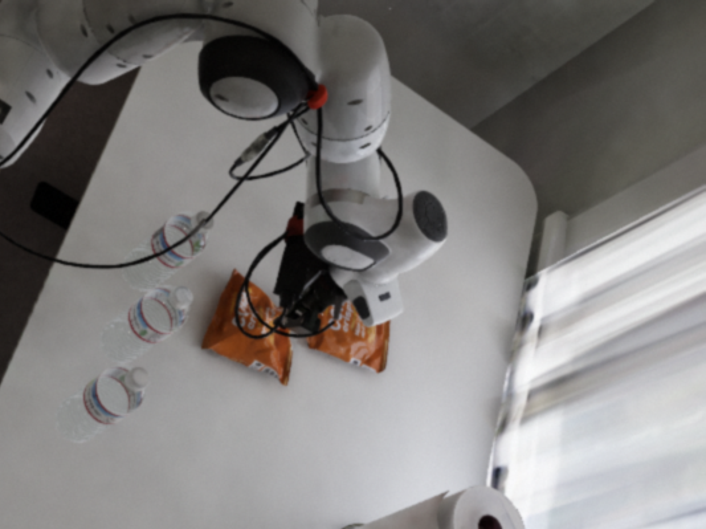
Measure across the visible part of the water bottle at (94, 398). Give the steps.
Actual size ≈ 6.2 cm
Edges: (85, 384), (112, 424)
Apparent size = √((112 − 85)² + (424 − 384)²) = 48 px
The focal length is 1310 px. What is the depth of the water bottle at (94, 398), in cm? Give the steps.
Distance = focal length × actual size ÷ apparent size = 1310 × 6.2 ÷ 48 = 169.2 cm
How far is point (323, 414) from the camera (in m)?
2.00
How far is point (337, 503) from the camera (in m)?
1.96
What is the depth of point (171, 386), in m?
1.87
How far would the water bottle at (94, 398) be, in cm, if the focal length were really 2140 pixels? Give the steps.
Distance = focal length × actual size ÷ apparent size = 2140 × 6.2 ÷ 48 = 276.4 cm
